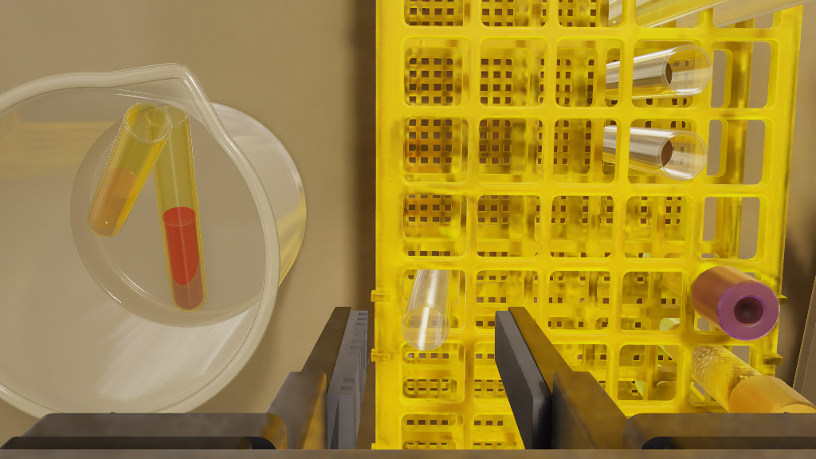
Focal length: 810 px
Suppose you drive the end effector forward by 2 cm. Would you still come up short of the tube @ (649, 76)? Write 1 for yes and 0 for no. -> 1
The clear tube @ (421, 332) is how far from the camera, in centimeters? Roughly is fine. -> 22
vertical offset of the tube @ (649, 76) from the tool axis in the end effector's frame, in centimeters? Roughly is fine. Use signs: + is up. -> 6
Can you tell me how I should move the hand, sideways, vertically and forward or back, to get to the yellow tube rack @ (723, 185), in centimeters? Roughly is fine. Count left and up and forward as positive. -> -8, 3, 4
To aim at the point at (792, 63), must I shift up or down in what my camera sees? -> up
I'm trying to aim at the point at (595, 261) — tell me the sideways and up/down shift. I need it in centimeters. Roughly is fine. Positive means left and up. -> -5, 1
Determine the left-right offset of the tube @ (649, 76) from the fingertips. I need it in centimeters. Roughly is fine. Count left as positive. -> -6
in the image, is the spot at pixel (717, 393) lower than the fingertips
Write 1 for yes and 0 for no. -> 1
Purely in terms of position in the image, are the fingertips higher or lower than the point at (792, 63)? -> lower
